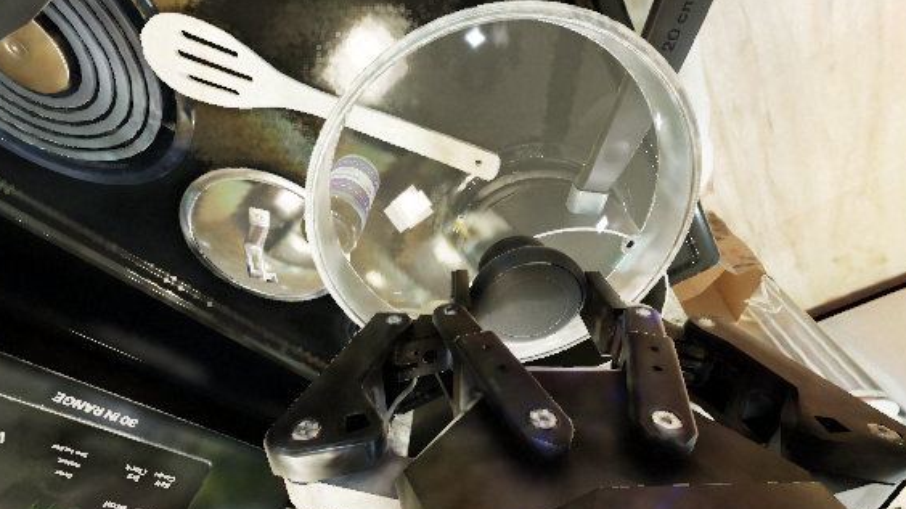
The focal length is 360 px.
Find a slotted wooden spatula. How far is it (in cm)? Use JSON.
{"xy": [155, 40], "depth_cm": 27.9}
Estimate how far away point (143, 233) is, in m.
0.406
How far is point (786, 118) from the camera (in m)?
1.191
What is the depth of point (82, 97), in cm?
30.4
